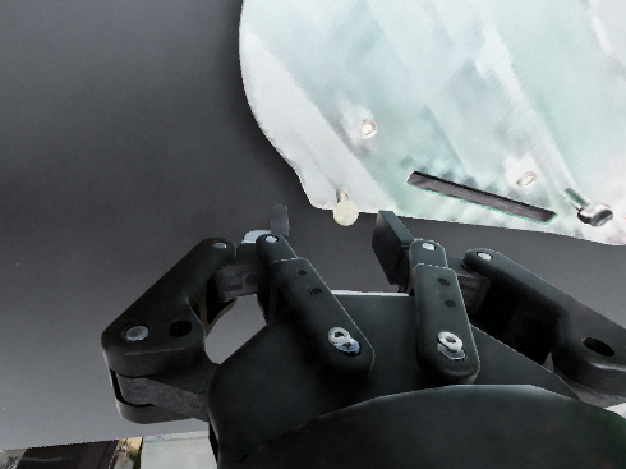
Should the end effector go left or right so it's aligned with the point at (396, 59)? right
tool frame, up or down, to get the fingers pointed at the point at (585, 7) up
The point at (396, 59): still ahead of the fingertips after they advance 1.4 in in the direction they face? No.
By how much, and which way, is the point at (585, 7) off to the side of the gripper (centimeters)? 10.6 right
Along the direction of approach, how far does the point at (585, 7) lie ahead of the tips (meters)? 0.015
